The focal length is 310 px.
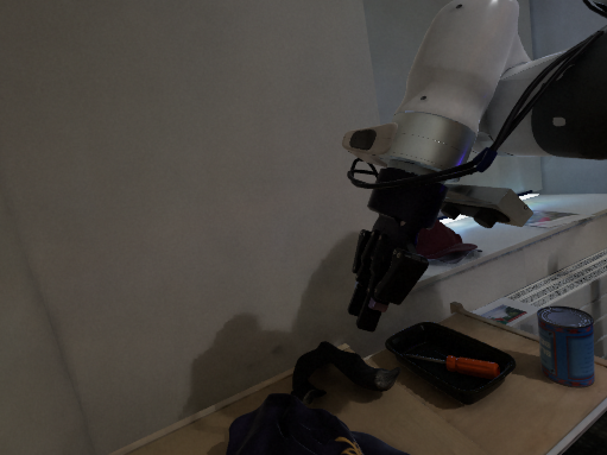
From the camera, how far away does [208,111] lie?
2.093 feet

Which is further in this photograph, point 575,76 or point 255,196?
point 255,196

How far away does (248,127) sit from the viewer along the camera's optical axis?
26.47 inches

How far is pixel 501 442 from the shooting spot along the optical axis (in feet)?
1.49

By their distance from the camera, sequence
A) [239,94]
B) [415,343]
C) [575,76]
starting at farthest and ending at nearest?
1. [415,343]
2. [239,94]
3. [575,76]

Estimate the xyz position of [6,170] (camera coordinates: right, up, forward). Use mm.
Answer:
(-500, 96, 523)

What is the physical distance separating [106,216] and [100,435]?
43.1cm

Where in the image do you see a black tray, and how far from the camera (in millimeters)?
[468, 386], 565 millimeters

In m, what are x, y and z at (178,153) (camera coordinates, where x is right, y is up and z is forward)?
(-0.250, 0.148, 0.623)

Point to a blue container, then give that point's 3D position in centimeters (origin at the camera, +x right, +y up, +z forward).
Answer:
(563, 339), at (43.2, -18.5, 51.5)

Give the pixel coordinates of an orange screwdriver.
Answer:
(466, 365)

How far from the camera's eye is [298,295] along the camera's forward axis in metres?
0.75

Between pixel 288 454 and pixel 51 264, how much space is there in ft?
1.70

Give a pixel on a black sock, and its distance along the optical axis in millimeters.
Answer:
(378, 378), 507 millimeters

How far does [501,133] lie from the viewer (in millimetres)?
229

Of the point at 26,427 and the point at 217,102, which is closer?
the point at 26,427

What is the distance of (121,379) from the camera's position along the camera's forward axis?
0.62 m

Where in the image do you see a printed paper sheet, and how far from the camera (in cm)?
(539, 217), 125.3 cm

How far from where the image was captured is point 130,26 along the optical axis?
0.57m

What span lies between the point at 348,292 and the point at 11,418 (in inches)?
25.36

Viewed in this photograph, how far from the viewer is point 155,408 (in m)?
0.65

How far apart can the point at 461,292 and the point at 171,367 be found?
32.94 inches
